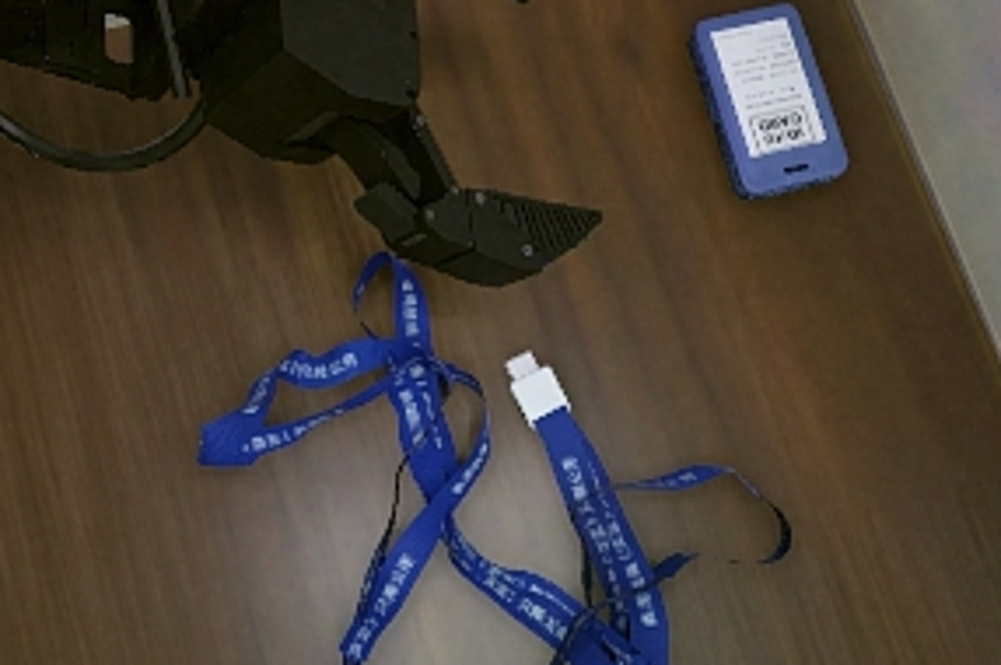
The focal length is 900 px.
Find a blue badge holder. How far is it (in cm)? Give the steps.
Position in the image: (768, 71)
Opposite edges: (742, 14), (797, 181)
Size in the image = √((797 - 742)² + (181 - 14)²) = 176 px
True size ≈ 10.8 cm
Distance from the camera = focal length · true size / size in the image = 900 · 10.8 / 176 = 55.2 cm
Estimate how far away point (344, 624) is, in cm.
47.9
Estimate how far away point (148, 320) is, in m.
0.500
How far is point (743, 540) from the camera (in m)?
0.504
